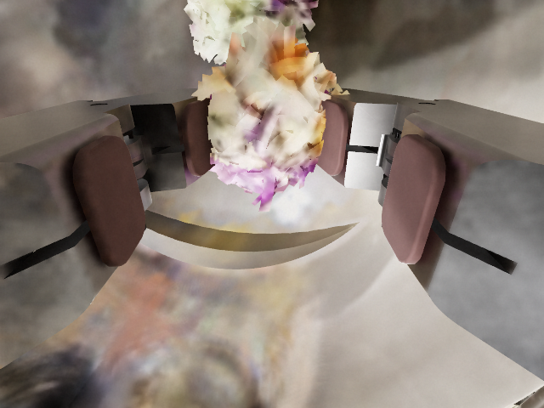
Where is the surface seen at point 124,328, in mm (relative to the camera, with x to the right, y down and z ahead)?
(-110, 93, 208)

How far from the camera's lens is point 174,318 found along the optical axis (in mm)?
219

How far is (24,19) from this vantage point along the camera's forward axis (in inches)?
6.61

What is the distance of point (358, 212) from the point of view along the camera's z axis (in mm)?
222

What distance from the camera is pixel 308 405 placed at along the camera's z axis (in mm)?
197

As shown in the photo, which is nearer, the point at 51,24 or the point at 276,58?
the point at 276,58

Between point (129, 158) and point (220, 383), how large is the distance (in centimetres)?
19.7

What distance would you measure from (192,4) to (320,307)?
22.0 cm

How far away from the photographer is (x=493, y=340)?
54 mm

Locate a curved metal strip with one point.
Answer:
[184, 245]

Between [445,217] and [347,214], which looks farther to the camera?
[347,214]

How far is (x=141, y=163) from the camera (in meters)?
0.10

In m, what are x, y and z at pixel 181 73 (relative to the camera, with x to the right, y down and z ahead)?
(-0.067, -0.096, 0.206)

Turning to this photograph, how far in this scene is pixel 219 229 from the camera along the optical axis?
23.2 centimetres

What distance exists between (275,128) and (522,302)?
0.310 ft

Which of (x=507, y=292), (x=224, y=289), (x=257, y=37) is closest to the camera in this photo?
(x=507, y=292)

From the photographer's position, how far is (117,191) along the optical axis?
2.64 inches

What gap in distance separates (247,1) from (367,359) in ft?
0.79
